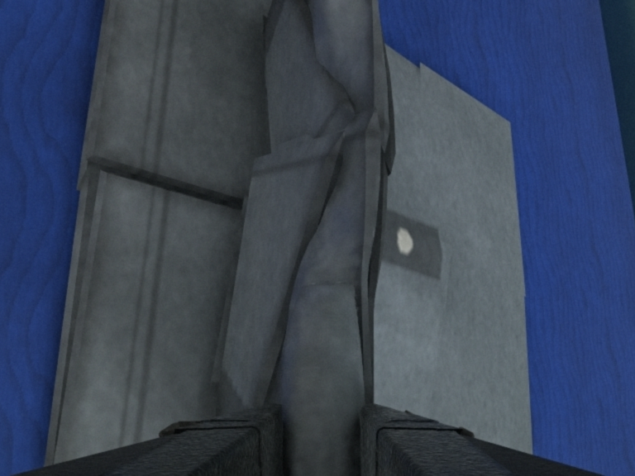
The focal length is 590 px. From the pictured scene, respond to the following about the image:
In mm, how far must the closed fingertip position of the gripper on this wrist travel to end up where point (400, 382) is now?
101

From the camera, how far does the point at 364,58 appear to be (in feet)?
0.44

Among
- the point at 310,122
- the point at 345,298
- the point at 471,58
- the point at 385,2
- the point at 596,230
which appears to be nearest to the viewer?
the point at 345,298

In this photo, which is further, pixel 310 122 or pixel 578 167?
pixel 578 167

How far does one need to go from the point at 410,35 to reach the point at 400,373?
0.17m

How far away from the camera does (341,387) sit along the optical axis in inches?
3.67

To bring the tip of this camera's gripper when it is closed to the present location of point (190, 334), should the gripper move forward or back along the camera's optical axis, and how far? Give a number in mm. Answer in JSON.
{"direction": "forward", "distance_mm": 63}

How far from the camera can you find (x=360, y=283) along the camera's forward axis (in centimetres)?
11.3

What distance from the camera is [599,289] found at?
0.37m

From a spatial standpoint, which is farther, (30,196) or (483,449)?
(30,196)

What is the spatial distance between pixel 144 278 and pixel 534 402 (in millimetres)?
215

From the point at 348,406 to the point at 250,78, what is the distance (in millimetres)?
140

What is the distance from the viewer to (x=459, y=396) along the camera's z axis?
224 millimetres

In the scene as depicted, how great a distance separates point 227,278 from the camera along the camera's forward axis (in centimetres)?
18.1

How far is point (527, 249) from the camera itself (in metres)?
0.32

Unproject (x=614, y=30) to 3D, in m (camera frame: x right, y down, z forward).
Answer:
(0.284, -0.199, 0.556)

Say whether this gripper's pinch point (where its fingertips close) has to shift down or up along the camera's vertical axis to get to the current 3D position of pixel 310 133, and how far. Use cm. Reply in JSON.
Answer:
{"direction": "up", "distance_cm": 5.8}

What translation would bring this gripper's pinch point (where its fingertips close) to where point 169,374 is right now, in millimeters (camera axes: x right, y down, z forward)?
(-41, 6, 57)

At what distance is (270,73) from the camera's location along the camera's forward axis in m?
0.19

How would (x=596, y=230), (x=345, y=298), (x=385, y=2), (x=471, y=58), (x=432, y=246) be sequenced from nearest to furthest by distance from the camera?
(x=345, y=298), (x=432, y=246), (x=385, y=2), (x=471, y=58), (x=596, y=230)

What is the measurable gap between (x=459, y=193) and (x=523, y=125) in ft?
0.40

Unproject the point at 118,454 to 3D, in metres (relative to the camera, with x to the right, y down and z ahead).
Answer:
(-0.022, 0.024, 0.066)

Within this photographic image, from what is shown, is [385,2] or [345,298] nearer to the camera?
[345,298]

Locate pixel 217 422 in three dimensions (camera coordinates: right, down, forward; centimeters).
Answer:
(-1.4, 2.6, 8.3)

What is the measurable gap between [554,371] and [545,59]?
0.666 feet

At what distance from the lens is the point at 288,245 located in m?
0.14

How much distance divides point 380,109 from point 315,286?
4.4 cm
